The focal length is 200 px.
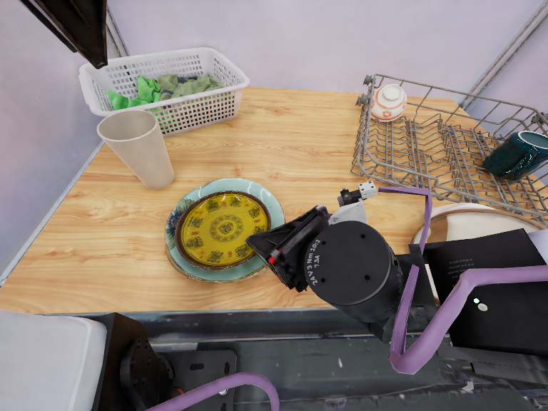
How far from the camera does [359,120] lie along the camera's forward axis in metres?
0.601

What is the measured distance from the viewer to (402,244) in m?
0.379

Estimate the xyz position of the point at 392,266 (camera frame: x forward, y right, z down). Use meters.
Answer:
(0.116, 0.069, 0.036)

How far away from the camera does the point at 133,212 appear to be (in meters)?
0.375

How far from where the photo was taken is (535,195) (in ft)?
1.513

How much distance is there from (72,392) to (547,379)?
25.3 cm

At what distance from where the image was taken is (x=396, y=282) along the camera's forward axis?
0.122 metres

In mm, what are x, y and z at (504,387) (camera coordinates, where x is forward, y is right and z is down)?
(260, 301, 238)

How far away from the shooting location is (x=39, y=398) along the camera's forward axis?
9.2cm

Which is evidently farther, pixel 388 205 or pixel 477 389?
pixel 388 205

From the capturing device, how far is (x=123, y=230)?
353 millimetres

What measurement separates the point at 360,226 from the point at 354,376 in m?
0.244

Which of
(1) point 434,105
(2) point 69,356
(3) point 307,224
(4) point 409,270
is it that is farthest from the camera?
(1) point 434,105

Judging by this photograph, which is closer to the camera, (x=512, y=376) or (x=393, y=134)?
(x=512, y=376)

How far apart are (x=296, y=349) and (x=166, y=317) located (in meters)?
0.193

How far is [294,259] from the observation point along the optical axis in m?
0.230

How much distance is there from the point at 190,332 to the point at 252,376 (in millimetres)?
170
